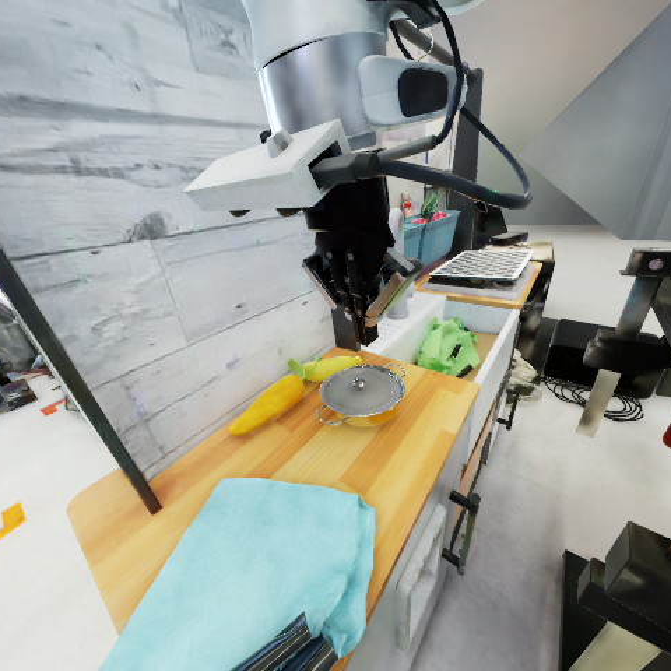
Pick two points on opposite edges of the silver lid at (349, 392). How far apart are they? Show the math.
True size ≈ 9.6 cm
Opposite edges: (320, 392), (399, 392)
Size in the image = 399 - 320 = 79 px
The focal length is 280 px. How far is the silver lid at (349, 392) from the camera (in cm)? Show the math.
Depth = focal length * true size / size in the image = 280 * 9.6 / 79 = 34.0 cm
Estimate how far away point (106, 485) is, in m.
0.295
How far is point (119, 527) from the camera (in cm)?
25.5
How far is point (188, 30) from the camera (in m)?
0.247
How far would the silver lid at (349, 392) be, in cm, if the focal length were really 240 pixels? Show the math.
Depth = focal length * true size / size in the image = 240 * 9.6 / 79 = 29.2 cm
